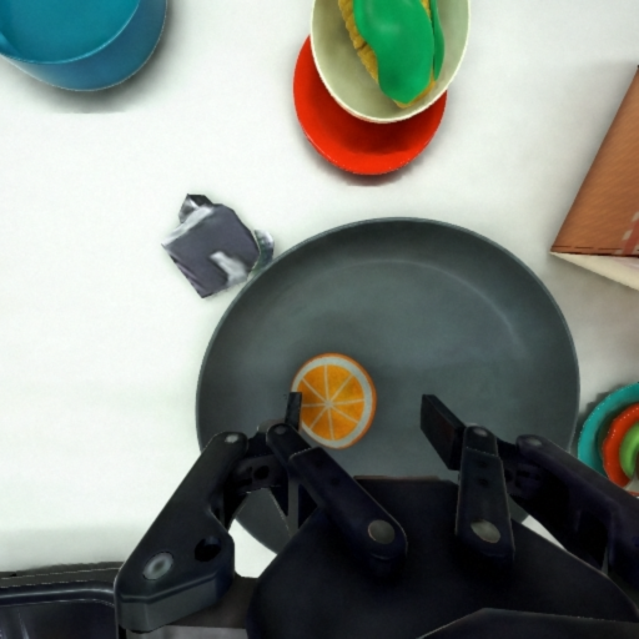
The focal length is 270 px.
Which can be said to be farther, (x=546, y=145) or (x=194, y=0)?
(x=546, y=145)

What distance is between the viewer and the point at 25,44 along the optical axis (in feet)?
0.536

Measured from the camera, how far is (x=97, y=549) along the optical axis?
0.223m

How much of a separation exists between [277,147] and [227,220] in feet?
0.192

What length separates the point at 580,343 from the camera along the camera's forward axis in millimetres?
214

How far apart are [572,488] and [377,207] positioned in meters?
0.173

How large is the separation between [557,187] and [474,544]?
0.237 meters

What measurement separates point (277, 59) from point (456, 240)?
0.161 m

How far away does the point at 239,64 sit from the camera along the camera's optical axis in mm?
174

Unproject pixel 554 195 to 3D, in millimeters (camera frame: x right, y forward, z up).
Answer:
(168, 195, 89)

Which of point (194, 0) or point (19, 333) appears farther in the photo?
point (19, 333)

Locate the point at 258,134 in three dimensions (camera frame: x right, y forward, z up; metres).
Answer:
(-0.040, 0.181, 0.122)

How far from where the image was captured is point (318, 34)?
150mm

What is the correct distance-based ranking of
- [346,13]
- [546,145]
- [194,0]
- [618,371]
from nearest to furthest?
[346,13] → [194,0] → [546,145] → [618,371]

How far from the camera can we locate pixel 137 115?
0.577 feet

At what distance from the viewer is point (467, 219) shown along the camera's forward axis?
195 mm

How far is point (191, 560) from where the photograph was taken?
0.198 feet
